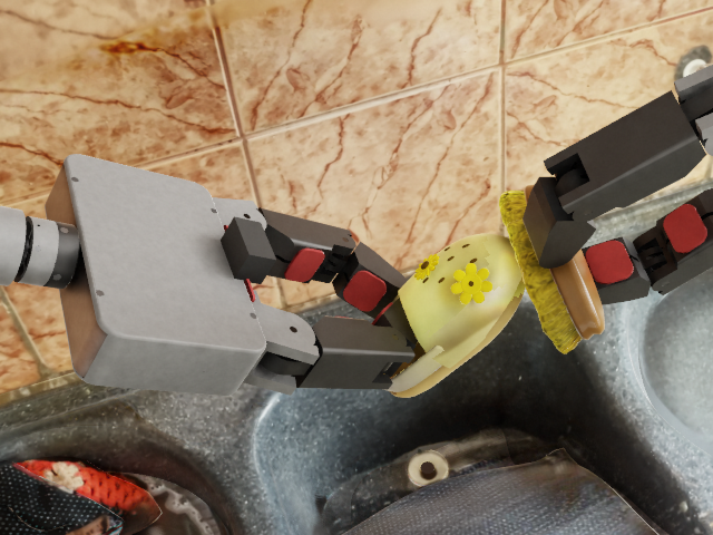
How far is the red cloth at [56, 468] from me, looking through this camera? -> ~112.9 centimetres
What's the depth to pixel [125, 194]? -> ~59.6 centimetres
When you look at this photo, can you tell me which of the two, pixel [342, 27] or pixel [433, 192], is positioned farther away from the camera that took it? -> pixel [433, 192]
